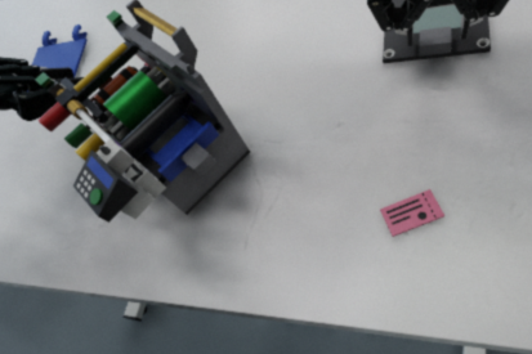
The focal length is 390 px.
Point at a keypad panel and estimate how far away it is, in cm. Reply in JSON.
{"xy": [129, 197], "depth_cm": 36.3}
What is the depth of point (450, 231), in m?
0.389
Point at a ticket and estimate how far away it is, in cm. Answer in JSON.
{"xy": [399, 215], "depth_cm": 40.6}
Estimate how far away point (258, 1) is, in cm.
61.0
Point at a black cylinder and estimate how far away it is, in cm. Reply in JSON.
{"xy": [160, 126], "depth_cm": 42.4}
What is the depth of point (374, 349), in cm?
108.0
